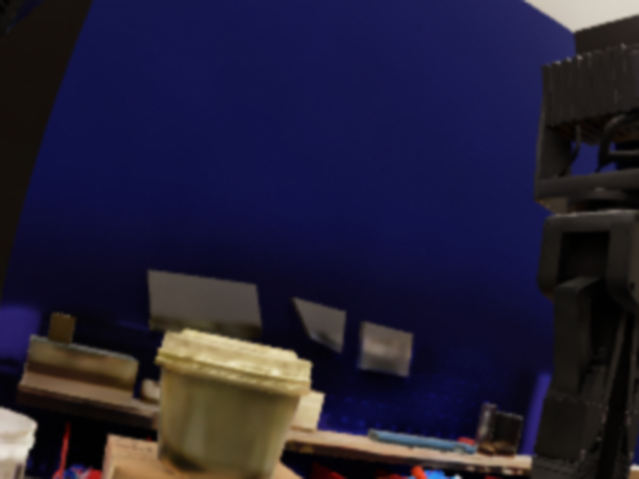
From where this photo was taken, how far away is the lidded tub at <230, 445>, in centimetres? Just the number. 39.4
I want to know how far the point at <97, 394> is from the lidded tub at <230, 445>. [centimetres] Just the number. 22.2
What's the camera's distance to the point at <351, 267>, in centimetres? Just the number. 75.1
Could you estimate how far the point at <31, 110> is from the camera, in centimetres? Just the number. 61.3
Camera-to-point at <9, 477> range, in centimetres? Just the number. 38.5
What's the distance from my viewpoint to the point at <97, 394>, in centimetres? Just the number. 54.4
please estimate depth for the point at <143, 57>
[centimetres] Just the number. 67.3
